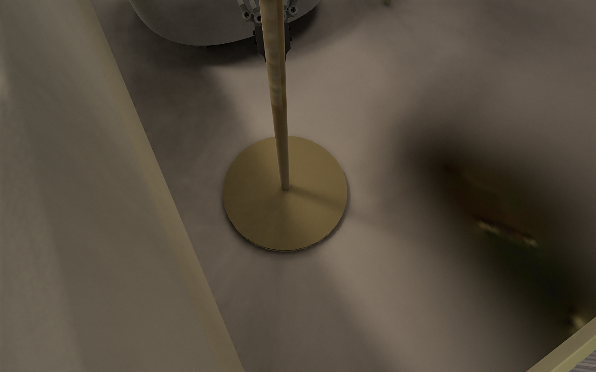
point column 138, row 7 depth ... 73 cm
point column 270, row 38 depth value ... 27 cm
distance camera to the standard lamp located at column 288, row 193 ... 67 cm
